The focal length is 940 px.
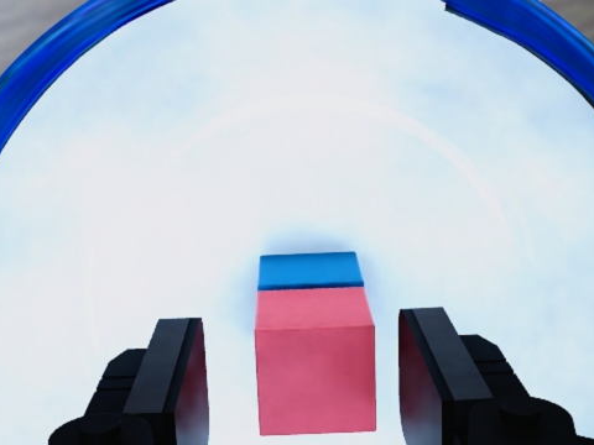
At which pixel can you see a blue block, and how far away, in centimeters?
(287, 273), 18.3 centimeters

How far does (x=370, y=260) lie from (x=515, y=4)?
6.5cm

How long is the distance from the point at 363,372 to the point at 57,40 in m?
0.07

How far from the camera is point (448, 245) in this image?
0.20 meters

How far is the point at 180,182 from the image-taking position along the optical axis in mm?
192

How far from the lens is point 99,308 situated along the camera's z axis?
7.77 inches

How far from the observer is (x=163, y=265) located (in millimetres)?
197

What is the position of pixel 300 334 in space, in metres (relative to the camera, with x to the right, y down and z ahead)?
(0.001, 0.019, 0.158)

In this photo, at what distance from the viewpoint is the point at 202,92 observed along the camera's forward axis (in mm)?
184

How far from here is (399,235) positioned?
0.645 feet

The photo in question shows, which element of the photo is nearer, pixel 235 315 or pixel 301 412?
pixel 301 412

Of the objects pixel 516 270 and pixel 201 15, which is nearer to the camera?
pixel 201 15

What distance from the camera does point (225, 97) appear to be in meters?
0.19

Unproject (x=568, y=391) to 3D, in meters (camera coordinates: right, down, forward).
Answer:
(0.055, 0.034, 0.192)

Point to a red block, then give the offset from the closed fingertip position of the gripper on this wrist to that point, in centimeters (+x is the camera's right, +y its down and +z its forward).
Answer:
(308, 339), offset (0.1, -0.6, 0.8)

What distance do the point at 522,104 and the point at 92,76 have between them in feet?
0.26

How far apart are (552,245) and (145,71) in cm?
8.8

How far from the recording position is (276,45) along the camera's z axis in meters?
0.18
